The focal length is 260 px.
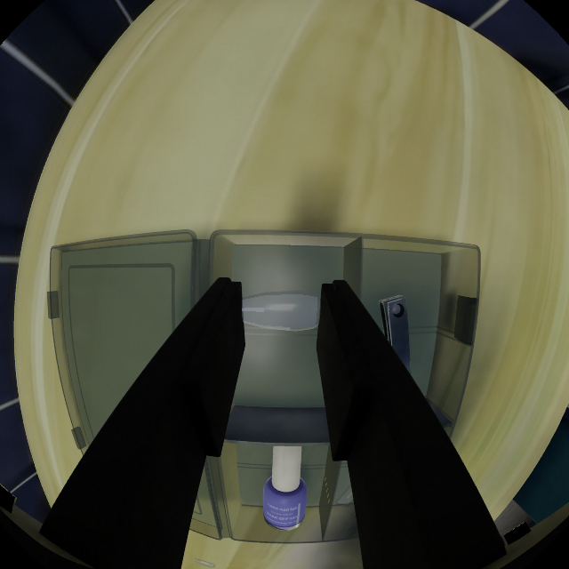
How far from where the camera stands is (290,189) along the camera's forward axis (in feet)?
0.45

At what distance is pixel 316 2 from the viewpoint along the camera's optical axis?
128mm

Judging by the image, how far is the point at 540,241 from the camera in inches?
5.34

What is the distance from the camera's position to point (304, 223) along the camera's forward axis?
0.449 feet

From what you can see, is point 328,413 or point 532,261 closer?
point 328,413

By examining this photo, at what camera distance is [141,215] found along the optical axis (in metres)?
0.14

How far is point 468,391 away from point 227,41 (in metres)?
0.32

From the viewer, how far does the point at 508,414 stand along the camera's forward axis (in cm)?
14.2

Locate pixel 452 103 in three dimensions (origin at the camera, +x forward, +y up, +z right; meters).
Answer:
(0.132, 0.139, 0.129)

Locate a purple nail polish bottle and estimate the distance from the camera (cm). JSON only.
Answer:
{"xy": [276, 501], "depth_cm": 11.4}

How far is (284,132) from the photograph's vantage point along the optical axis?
5.30 inches

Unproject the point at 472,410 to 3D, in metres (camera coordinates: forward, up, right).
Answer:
(0.141, -0.096, 0.143)

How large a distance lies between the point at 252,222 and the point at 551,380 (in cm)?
31.1

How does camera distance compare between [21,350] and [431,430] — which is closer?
[431,430]

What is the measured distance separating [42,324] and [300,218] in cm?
21.7

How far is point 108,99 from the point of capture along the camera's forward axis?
0.436 feet

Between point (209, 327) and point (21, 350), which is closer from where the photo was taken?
point (209, 327)

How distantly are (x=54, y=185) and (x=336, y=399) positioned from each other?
238 millimetres
